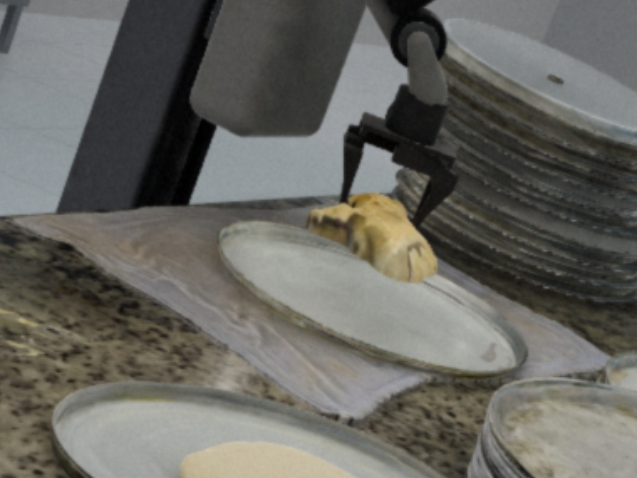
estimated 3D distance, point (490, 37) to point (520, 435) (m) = 1.00
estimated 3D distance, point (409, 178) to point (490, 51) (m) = 0.20
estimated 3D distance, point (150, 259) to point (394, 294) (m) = 0.32
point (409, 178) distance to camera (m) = 2.36
